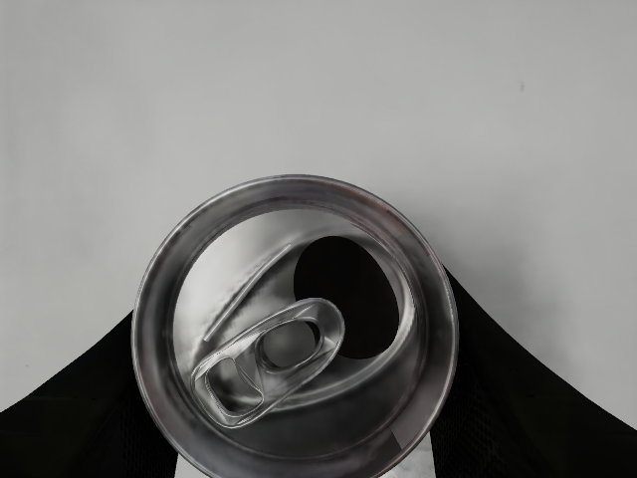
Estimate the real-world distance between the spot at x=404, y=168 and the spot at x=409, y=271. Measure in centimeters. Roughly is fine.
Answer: It comes to 16 centimeters.
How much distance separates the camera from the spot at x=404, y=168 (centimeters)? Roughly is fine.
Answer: I'd say 22 centimeters.
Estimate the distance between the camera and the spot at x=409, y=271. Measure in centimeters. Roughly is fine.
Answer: The depth is 7 centimeters.
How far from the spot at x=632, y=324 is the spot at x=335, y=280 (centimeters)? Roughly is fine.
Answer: About 17 centimeters, straight-line.
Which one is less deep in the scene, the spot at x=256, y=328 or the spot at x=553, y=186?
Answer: The spot at x=256, y=328 is in front.
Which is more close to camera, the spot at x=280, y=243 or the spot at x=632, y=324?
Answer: The spot at x=280, y=243 sits closer.
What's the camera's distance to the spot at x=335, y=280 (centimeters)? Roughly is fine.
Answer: I'd say 20 centimeters.
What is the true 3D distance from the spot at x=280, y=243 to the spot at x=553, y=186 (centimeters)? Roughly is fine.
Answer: Just about 21 centimeters.
